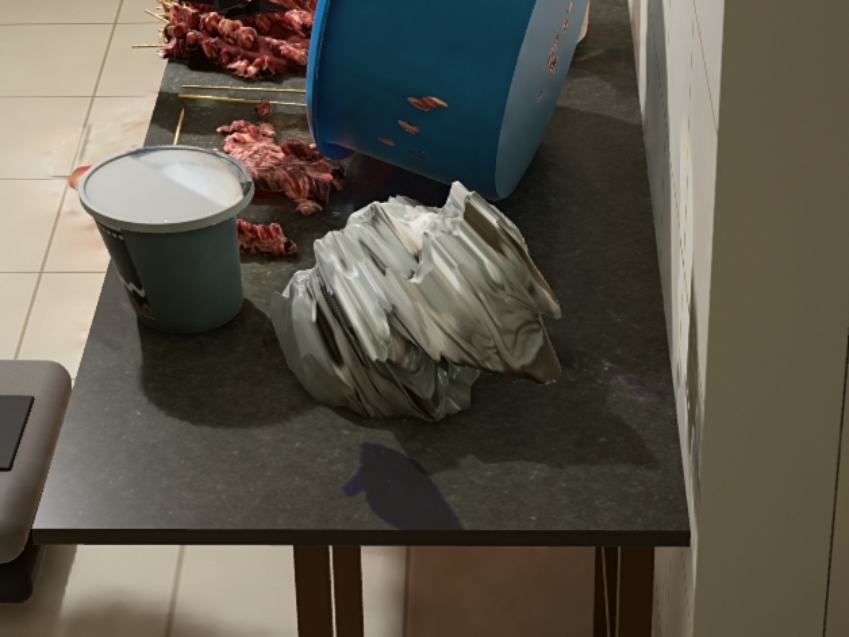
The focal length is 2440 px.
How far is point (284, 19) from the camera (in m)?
3.626
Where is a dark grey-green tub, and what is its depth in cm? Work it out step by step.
Pixel: (211, 288)
Opposite edges: (119, 275), (240, 272)
Span in pixels = √((240 - 119)² + (275 - 272)²) = 121 px
True span ≈ 15.0 cm
Distance = focal length · true span / span in pixels = 2440 · 15.0 / 121 = 302.5 cm
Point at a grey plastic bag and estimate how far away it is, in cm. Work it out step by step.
Pixel: (421, 275)
Opposite edges: (282, 350), (536, 268)
Span in pixels = √((536 - 282)² + (350 - 268)²) = 267 px
True span ≈ 32.3 cm
Distance = focal length · true span / span in pixels = 2440 · 32.3 / 267 = 295.2 cm
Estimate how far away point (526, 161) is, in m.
3.305
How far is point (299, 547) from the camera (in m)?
2.844
